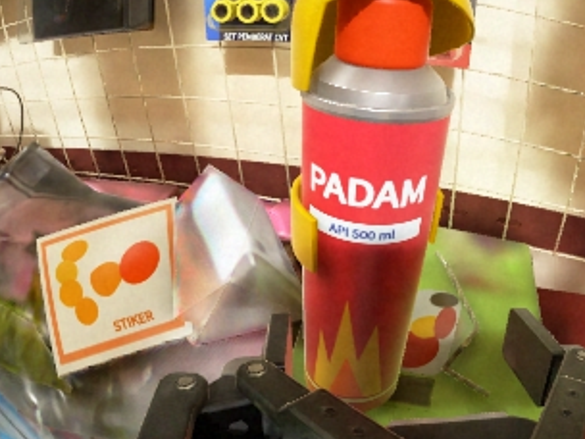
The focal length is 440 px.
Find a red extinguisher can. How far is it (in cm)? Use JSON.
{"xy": [360, 345], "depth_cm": 19.9}
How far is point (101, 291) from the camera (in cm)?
26.2
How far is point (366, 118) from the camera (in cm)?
12.9
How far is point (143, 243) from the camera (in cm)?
30.1
